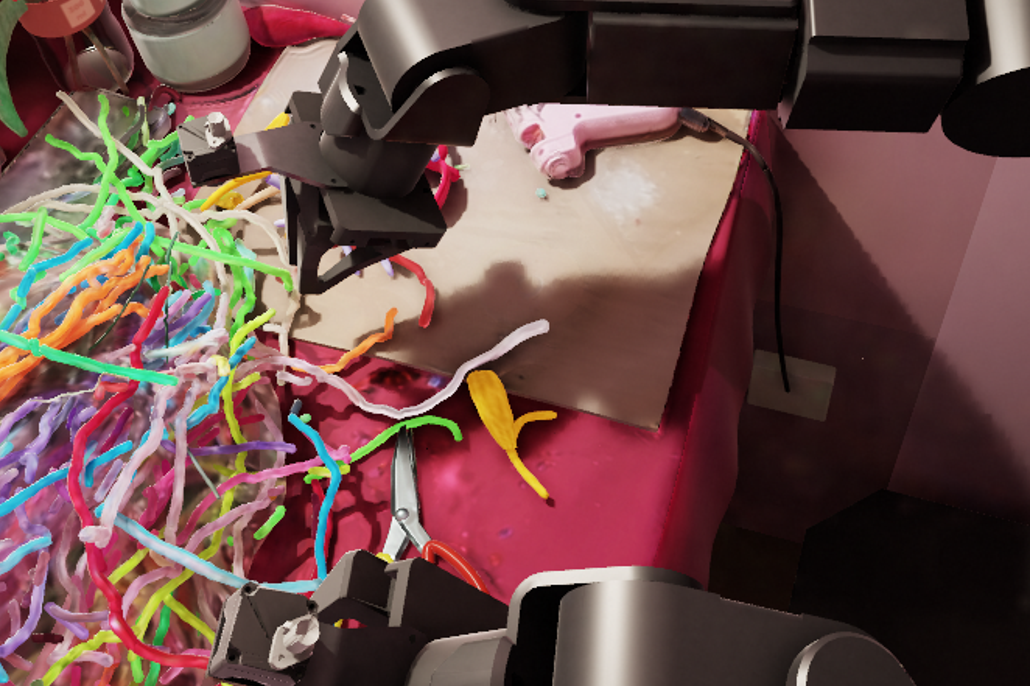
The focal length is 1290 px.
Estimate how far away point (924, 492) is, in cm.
130.1
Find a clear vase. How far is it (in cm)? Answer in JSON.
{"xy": [55, 22], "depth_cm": 88.5}
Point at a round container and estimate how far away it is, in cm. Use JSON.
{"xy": [171, 58], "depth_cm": 91.7}
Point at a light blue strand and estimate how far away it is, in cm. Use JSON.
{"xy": [190, 557], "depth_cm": 63.4}
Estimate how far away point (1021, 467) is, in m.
1.204
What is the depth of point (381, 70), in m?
0.634
